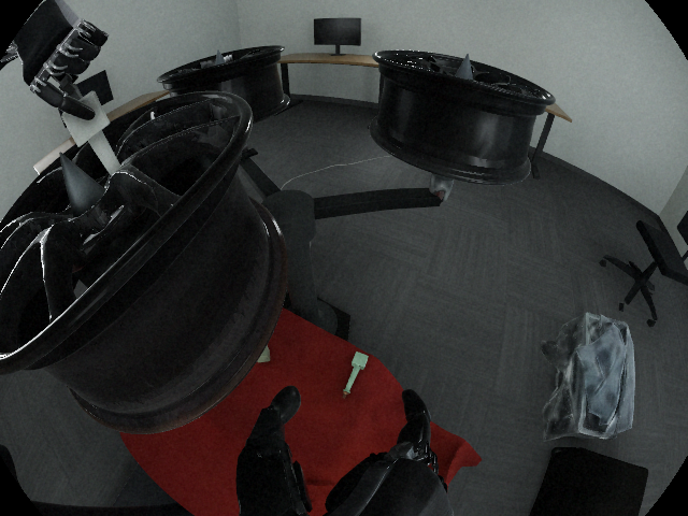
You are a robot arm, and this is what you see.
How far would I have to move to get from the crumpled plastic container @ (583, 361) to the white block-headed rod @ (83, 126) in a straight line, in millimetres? 1537 mm.
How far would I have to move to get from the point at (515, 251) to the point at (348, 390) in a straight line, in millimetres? 1393 mm.
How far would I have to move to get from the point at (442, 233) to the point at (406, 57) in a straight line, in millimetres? 1182 mm.
